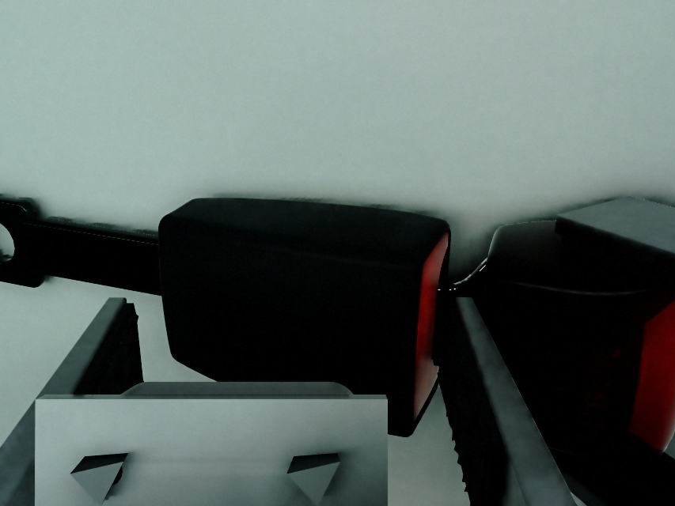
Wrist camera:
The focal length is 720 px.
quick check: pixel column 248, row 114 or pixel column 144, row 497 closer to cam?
Pixel column 144, row 497.

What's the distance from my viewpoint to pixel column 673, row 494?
0.158 metres.

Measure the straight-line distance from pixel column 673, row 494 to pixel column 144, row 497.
0.140 metres.

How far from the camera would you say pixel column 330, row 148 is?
0.187 metres.

